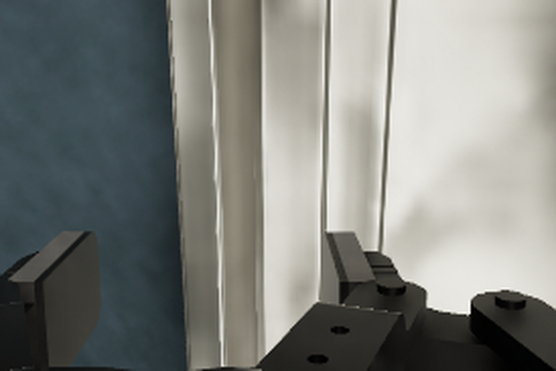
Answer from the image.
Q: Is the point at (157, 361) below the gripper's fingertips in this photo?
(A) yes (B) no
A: (A)
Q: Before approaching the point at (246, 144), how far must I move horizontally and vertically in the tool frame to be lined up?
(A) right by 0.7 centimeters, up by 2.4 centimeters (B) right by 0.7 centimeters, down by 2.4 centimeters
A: (A)
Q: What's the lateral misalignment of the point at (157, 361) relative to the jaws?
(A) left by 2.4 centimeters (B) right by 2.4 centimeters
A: (A)
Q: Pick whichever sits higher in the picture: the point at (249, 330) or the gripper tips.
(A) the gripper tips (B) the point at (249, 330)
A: (A)
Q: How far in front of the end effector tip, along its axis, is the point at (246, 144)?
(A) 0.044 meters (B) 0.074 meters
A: (A)
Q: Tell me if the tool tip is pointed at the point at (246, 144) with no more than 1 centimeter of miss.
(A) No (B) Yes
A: (A)
